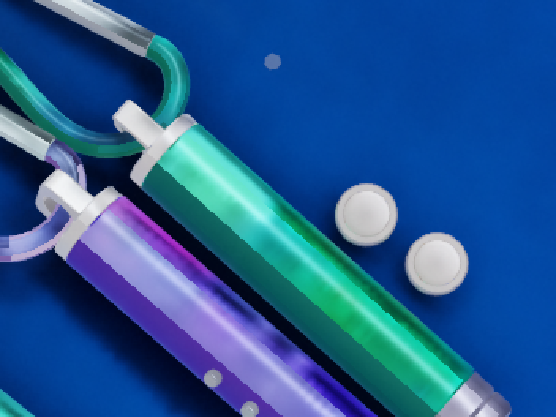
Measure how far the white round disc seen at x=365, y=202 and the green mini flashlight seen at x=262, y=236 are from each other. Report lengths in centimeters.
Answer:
1.9 centimetres
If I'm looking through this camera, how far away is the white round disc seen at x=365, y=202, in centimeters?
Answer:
42.9 centimetres
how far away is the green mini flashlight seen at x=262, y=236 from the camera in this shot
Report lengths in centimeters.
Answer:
41.9 centimetres
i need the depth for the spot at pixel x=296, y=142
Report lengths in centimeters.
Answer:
43.5 centimetres
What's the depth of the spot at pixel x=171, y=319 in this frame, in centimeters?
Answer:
41.8 centimetres
